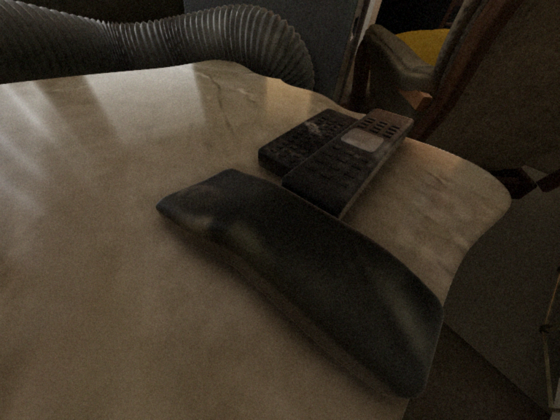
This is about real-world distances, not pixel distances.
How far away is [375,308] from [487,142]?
714 millimetres

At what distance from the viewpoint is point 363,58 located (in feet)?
2.22

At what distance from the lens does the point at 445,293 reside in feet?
0.37

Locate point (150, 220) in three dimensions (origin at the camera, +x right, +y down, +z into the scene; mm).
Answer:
(-91, 7, 136)

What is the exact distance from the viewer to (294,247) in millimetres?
84

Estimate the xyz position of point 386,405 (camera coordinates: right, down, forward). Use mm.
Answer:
(45, 82, 81)

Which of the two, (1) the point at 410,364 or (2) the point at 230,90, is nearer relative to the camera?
(1) the point at 410,364

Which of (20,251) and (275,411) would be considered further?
(20,251)

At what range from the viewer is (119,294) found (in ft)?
0.34

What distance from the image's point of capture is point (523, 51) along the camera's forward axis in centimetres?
34.1

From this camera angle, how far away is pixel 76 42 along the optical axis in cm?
36.7

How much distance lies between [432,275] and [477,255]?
1.01m

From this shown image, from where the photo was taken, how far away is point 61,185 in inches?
6.05

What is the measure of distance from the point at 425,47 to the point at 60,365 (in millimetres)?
1038

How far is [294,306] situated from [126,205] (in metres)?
0.14

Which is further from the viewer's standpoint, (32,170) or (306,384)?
(32,170)

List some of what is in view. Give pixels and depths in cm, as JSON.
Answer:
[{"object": "black remote control", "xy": [372, 135], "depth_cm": 18.0}]

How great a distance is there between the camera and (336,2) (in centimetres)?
42.9
